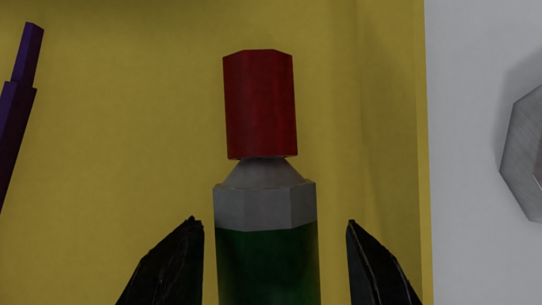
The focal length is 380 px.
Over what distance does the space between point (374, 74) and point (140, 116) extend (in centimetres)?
8.3

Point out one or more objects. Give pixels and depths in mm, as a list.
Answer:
- cap (258, 135): 112 mm

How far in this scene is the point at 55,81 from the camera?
0.442 ft

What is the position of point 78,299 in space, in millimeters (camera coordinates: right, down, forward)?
(-69, 53, 136)

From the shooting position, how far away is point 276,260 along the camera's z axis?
10.8 cm

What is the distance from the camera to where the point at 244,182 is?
112mm

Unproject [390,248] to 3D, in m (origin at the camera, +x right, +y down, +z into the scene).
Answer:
(0.038, 0.031, 0.119)

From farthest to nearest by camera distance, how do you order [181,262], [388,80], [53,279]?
[53,279] > [388,80] > [181,262]

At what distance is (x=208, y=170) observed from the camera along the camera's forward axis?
5.46 inches

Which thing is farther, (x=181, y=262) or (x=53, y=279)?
(x=53, y=279)

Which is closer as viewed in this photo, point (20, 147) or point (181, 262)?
point (181, 262)

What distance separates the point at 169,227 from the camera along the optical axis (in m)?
0.138

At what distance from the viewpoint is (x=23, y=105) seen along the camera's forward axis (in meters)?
0.128

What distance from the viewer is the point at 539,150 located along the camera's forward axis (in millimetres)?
133

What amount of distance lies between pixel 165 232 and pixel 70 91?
2.36 inches

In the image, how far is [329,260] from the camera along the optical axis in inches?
5.61

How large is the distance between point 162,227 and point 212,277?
2.6 centimetres

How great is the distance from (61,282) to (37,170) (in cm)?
4.1
